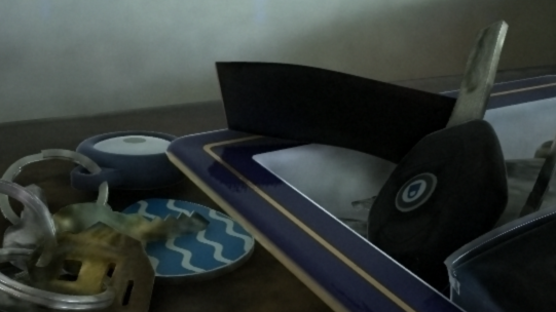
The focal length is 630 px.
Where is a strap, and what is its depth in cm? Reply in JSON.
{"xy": [323, 115], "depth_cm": 16.8}
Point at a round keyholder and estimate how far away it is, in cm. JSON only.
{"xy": [101, 161], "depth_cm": 18.4}
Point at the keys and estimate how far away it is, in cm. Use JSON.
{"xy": [49, 240], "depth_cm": 14.3}
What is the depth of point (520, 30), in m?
0.350
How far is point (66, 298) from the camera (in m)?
0.128
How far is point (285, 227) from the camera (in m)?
0.127
